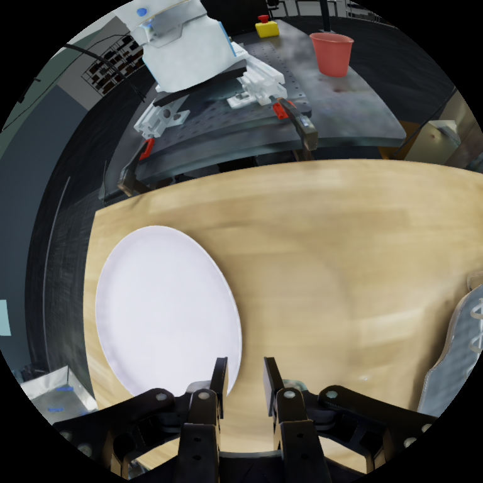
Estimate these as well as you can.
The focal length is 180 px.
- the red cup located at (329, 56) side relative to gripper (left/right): right
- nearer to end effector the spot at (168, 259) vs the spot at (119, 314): spot at (168, 259)
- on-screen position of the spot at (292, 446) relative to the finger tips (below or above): below
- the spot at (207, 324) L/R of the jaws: left
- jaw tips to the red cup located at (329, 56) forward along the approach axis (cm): 1.8
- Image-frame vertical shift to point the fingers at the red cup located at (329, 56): up
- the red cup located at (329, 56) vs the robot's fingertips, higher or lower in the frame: higher
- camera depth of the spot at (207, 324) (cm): 17.3
